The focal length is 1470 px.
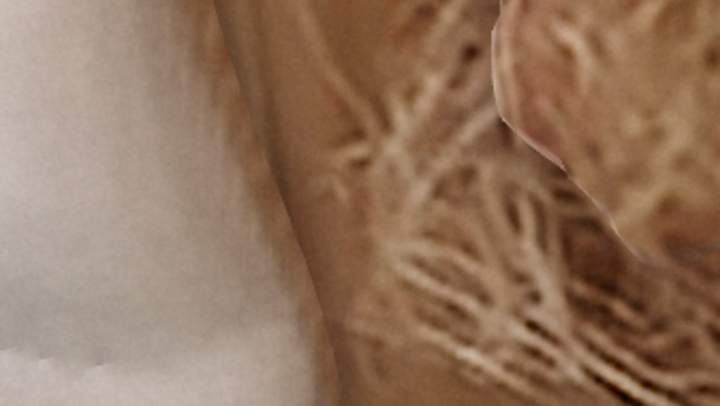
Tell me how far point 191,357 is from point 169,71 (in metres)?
0.035

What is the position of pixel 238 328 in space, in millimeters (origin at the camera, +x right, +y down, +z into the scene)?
(-15, 15, 180)

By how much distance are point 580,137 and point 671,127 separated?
12 mm

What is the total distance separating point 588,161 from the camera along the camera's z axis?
5.51 inches

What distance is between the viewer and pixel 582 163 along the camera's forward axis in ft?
0.463

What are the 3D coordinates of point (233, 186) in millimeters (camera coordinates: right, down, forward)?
(-15, -2, 176)

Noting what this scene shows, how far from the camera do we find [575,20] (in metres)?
0.138

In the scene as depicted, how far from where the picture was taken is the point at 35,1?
168 millimetres

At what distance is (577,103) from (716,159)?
1.6 centimetres

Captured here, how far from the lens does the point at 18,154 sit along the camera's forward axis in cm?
17.1

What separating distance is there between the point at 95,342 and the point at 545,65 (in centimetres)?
6.9

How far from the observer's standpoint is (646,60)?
131 mm

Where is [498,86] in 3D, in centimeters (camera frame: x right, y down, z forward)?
(1.4, -1.2, 15.2)

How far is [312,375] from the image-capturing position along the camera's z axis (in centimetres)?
18.3

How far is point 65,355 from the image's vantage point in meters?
0.179

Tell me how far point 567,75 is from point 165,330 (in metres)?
0.064

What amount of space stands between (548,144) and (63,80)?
5.9 centimetres

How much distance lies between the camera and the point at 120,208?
0.174 m
